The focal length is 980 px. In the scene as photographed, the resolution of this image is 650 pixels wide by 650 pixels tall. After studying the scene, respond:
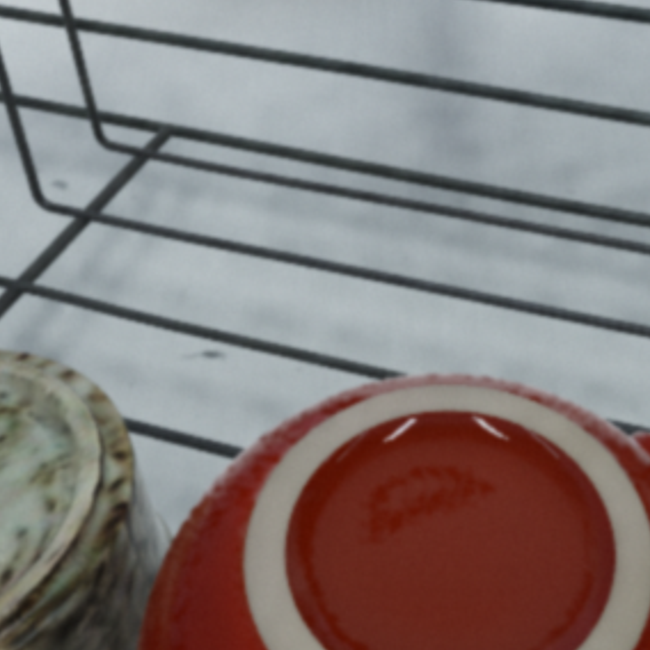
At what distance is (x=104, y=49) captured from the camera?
39.9 cm

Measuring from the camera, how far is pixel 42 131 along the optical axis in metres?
0.36

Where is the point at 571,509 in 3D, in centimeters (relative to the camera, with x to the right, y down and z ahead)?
(3.2, 2.4, 12.8)

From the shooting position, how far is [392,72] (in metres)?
0.27

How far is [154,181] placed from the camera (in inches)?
13.08

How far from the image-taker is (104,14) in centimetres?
42.1

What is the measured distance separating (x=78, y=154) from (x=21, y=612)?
0.743 ft

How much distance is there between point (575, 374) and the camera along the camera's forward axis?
0.26 meters

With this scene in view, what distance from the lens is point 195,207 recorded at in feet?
1.05

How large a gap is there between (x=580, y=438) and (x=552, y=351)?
13.4 centimetres

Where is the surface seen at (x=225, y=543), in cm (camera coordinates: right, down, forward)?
(-1.2, 2.7, 13.1)

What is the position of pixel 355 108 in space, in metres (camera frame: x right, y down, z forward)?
(0.012, -0.080, 0.357)

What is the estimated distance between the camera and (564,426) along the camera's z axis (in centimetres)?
13.5

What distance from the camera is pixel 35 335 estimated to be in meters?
0.28
